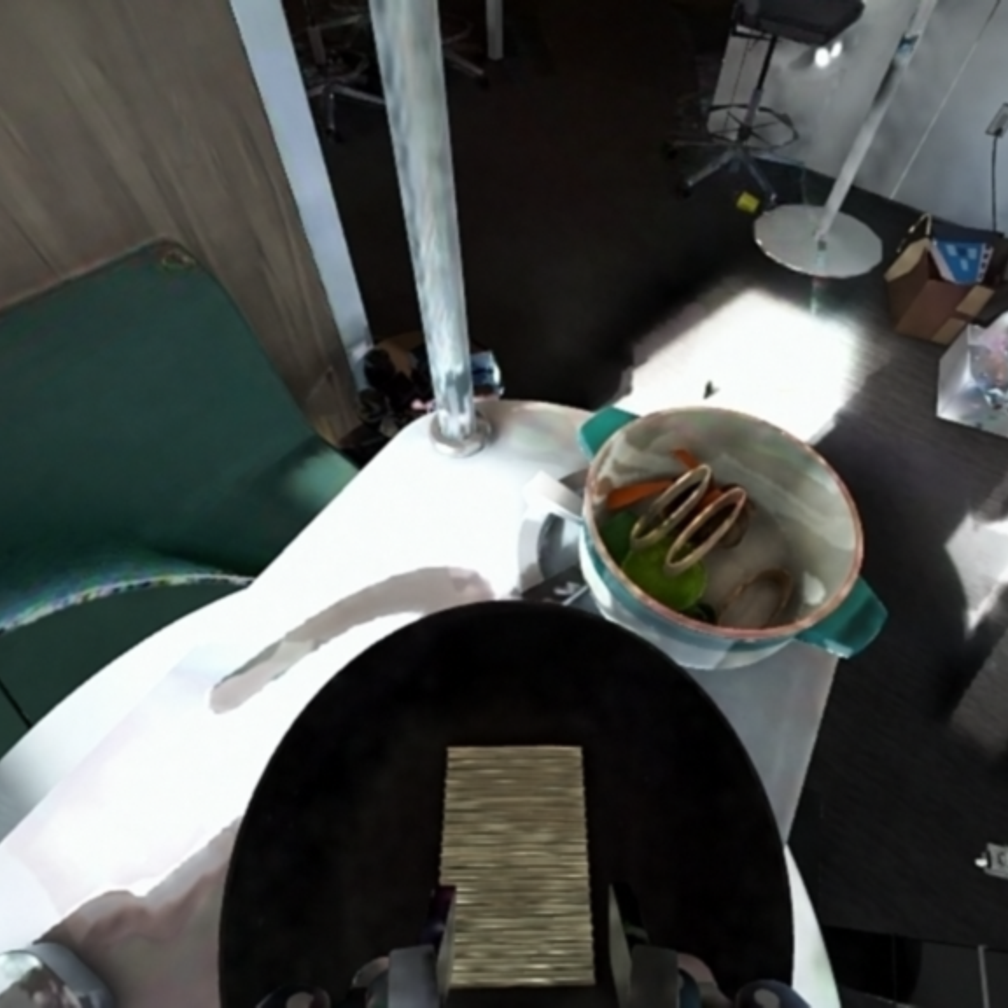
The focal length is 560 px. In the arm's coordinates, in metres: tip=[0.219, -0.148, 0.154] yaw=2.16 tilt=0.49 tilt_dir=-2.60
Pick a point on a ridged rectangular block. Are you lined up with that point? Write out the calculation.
Ridged rectangular block: at (536, 839)
Spot straight below the gripper: (529, 906)
Error right in the image ~ 0.002 m
Error up in the image ~ 0.021 m
Image right, in the arm's axes = (cos(yaw), sin(yaw)) = (cos(2.16), sin(2.16)) = (-0.556, 0.831)
Image up, in the arm's axes = (-sin(yaw), cos(yaw)) = (-0.831, -0.556)
Move = error right * image right + error up * image up = 0.002 * (-0.556, 0.831) + 0.021 * (-0.831, -0.556) = (-0.019, -0.010) m
Goal = tip + move = (0.219, -0.148) + (-0.019, -0.010) = (0.200, -0.158) m
Length of the move = sqrt((-0.019)**2 + (-0.010)**2) = 0.021 m
Lined up (within 0.02 m)? 0.021 >= 0.02, so no
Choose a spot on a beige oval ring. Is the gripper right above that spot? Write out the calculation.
Beige oval ring: at (674, 571)
Spot straight below the gripper: (529, 906)
Error right in the image ~ 0.067 m
Error up in the image ~ 0.129 m
Image right, in the arm's axes = (cos(yaw), sin(yaw)) = (cos(2.16), sin(2.16)) = (-0.556, 0.831)
Image up, in the arm's axes = (-sin(yaw), cos(yaw)) = (-0.831, -0.556)
Move = error right * image right + error up * image up = 0.067 * (-0.556, 0.831) + 0.129 * (-0.831, -0.556) = (-0.144, -0.016) m
Goal = tip + move = (0.219, -0.148) + (-0.144, -0.016) = (0.075, -0.164) m
Length of the move = sqrt((-0.144)**2 + (-0.016)**2) = 0.145 m
Lined up (within 0.02 m)? 0.145 >= 0.02, so no
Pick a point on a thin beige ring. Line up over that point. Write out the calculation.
Thin beige ring: at (704, 469)
Spot straight below the gripper: (529, 906)
Error right in the image ~ 0.087 m
Error up in the image ~ 0.181 m
Image right, in the arm's axes = (cos(yaw), sin(yaw)) = (cos(2.16), sin(2.16)) = (-0.556, 0.831)
Image up, in the arm's axes = (-sin(yaw), cos(yaw)) = (-0.831, -0.556)
Move = error right * image right + error up * image up = 0.087 * (-0.556, 0.831) + 0.181 * (-0.831, -0.556) = (-0.199, -0.028) m
Goal = tip + move = (0.219, -0.148) + (-0.199, -0.028) = (0.020, -0.176) m
Length of the move = sqrt((-0.199)**2 + (-0.028)**2) = 0.201 m
Lined up to begin with (within 0.02 m)? 0.201 >= 0.02, so no
